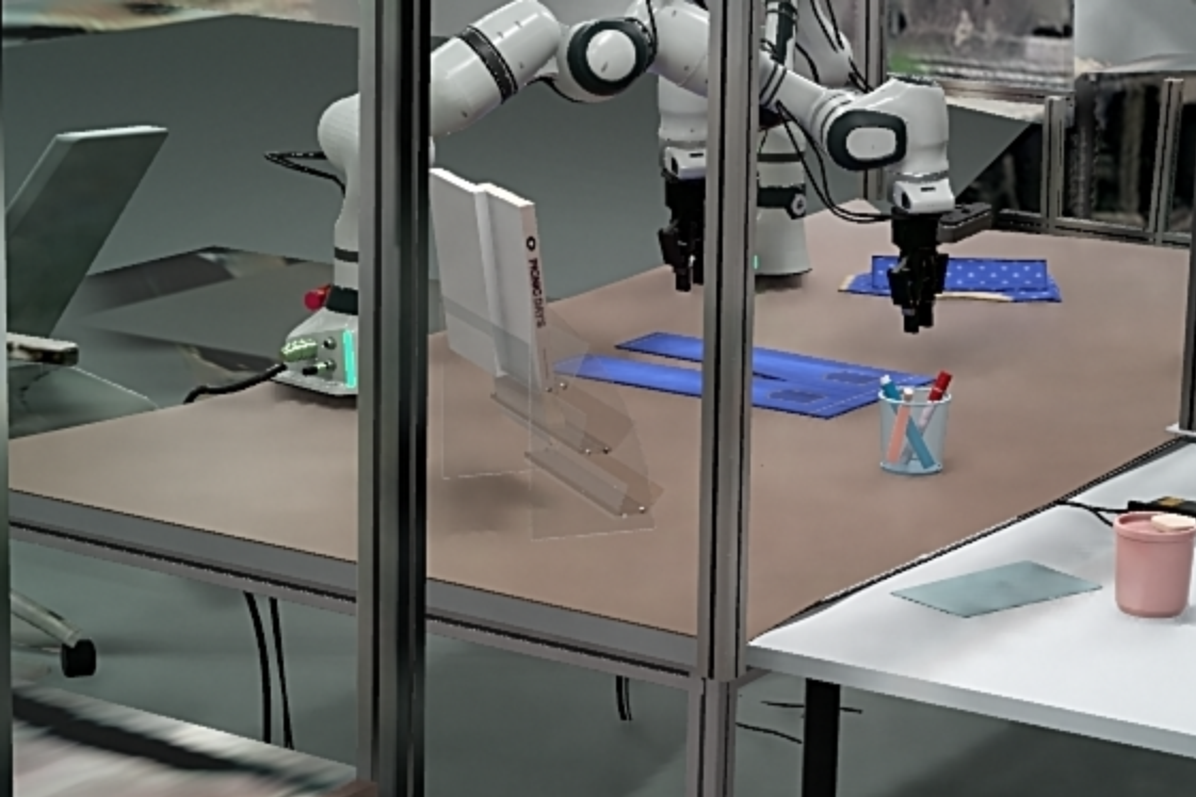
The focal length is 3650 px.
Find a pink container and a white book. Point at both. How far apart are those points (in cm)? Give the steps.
Pink container: pixel (1162, 582), depth ≈ 408.7 cm
White book: pixel (465, 284), depth ≈ 445.8 cm
Gap in the image plane ≈ 87.4 cm
Depth gap = 445.8 − 408.7 = 37.1 cm
Straight-line distance = √(gap in the image plane² + depth gap²) = √(87.4² + 37.1²) = 94.9 cm
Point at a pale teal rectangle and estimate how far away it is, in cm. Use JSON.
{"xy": [968, 597], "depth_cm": 415.5}
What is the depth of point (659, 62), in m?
5.030
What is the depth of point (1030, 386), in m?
5.220
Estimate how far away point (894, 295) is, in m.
5.174
